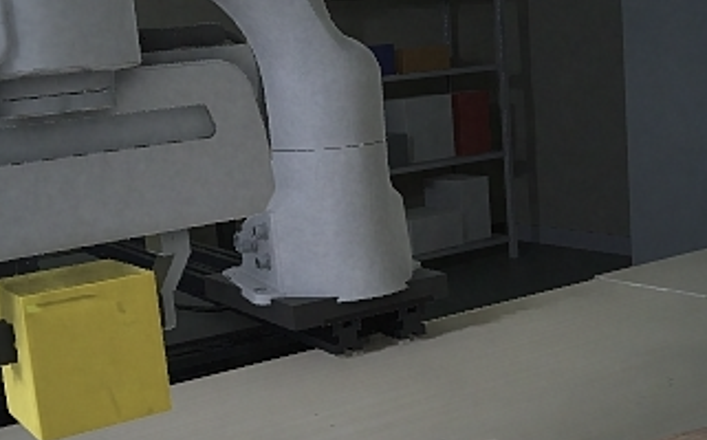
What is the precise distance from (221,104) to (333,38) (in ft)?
1.54

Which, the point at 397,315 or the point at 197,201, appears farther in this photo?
the point at 397,315

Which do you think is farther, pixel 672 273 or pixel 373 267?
pixel 672 273

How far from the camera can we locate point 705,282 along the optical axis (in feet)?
3.69

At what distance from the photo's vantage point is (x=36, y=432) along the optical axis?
42.2 centimetres

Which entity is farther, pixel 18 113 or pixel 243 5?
pixel 243 5

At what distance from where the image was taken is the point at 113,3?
0.41 meters

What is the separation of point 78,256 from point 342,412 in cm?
89.9

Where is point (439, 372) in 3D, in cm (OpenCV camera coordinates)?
(7.4, 13.2, 88.5)

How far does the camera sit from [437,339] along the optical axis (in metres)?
0.99

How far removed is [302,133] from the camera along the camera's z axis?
0.93 metres

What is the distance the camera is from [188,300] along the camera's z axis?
120.4 cm

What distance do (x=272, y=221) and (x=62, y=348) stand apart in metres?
0.54

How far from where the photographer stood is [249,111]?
1.542 ft

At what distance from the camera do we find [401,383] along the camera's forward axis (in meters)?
0.86

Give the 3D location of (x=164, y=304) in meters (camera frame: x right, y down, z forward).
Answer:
(-0.087, 0.039, 0.463)

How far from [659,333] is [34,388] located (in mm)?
680
